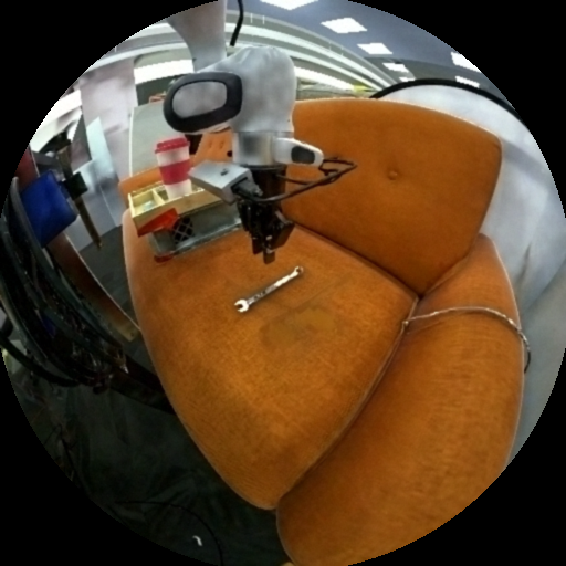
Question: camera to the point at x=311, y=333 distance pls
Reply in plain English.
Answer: The z-distance from the camera to the point at x=311, y=333 is 13.0 inches.

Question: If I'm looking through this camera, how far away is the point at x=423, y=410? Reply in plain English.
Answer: The scene depth at the point at x=423, y=410 is 6.0 inches.

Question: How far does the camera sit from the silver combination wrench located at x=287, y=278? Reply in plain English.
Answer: The depth of the silver combination wrench located at x=287, y=278 is 16.6 inches.

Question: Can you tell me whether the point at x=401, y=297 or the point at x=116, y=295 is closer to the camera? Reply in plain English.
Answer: Depth-wise, of the point at x=401, y=297 and the point at x=116, y=295, the nearer is the point at x=401, y=297.

